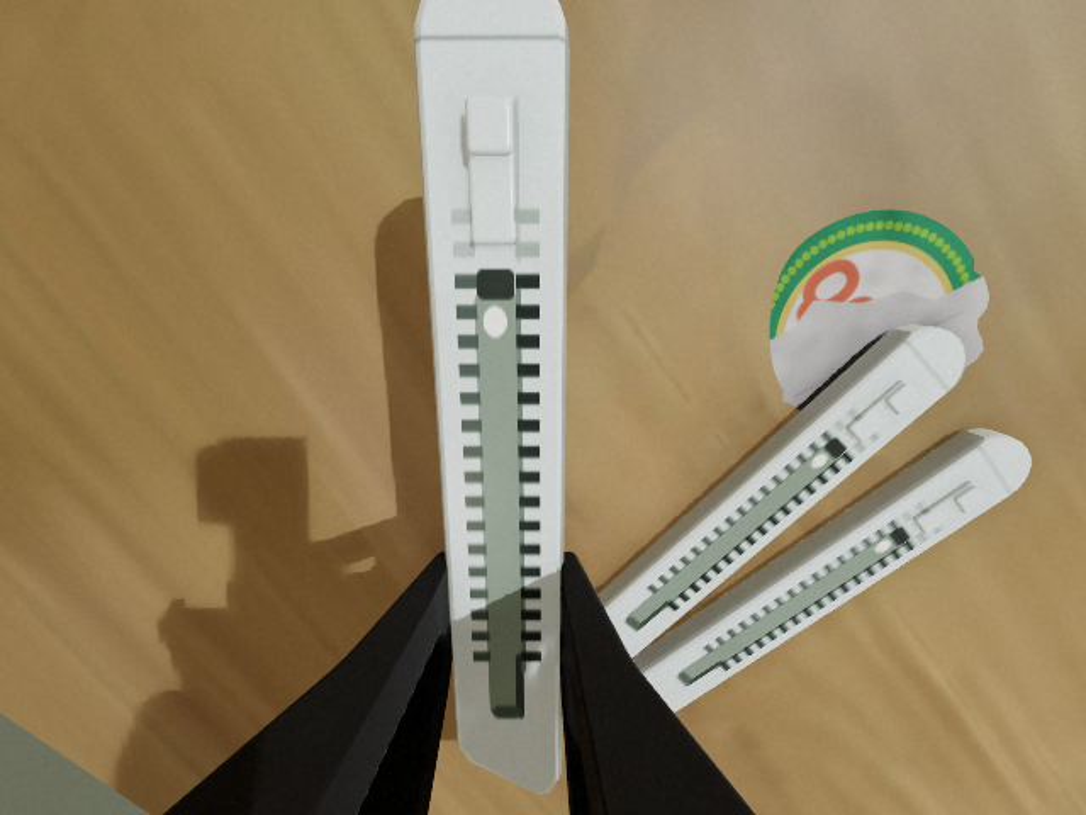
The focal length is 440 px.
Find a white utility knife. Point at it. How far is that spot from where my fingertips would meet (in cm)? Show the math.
Where the fingertips would meet: pixel (508, 572), depth ~ 9.4 cm
White utility knife: pixel (496, 318), depth ~ 7.1 cm
Ahead = object depth - fingertip depth = 7.1 - 9.4 = -2.3 cm
Right of the fingertips ~ 0.0 cm
Down from the fingertips ~ -5.0 cm
Straight-line distance = sqrt(ahead**2 + right**2 + down**2) = sqrt((-2.3)**2 + 0.0**2 + (-5.0)**2) = 5.5 cm
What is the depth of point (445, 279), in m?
0.070
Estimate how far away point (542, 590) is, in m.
0.084
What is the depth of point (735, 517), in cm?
13.8
